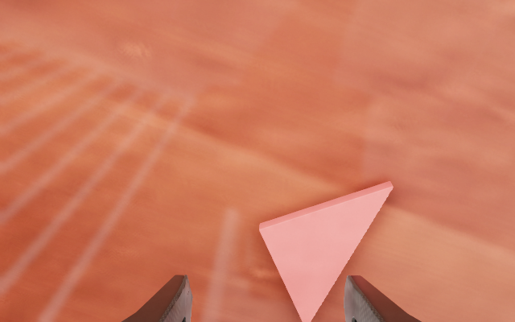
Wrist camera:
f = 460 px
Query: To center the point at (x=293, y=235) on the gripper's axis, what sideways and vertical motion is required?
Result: The end effector points straight at the point at (x=293, y=235) after shifting 10 millimetres right and 6 millimetres up.
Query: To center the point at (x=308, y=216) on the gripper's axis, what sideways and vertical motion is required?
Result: The end effector points straight at the point at (x=308, y=216) after shifting 16 millimetres right and 15 millimetres up.
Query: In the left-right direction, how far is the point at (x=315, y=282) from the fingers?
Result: I need to move sideways to line up with the point at (x=315, y=282), and the move is 20 millimetres right.
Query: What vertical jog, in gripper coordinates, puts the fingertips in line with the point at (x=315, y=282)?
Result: For the arm to point straight at the point at (x=315, y=282), its up/down shift in the gripper's frame is 16 millimetres down.
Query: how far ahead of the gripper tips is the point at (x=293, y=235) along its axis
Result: The remaining forward travel before the fingers are even with the point at (x=293, y=235) is 25 millimetres.
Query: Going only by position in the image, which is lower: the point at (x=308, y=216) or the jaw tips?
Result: In the image, the jaw tips appear lower than the point at (x=308, y=216).
